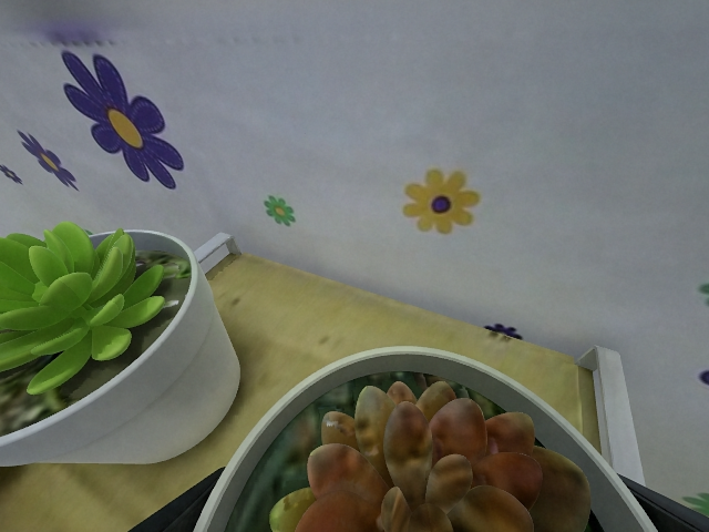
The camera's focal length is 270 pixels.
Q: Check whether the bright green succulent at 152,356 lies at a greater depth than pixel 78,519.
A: no
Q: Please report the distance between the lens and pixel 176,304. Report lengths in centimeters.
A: around 11.9 centimeters
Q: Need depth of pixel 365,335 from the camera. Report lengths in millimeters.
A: around 192 millimeters
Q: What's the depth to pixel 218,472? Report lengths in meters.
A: around 0.069 meters
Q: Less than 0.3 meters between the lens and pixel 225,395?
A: yes
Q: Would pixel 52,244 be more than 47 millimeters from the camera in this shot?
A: yes
